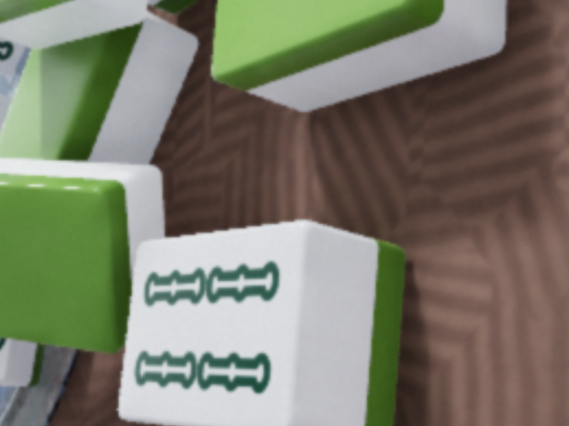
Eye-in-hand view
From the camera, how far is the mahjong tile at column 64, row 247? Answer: Approximately 20.7 cm
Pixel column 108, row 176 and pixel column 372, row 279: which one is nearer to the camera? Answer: Pixel column 372, row 279
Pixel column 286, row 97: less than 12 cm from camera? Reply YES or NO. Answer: NO
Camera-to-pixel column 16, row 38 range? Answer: Approximately 24.4 cm
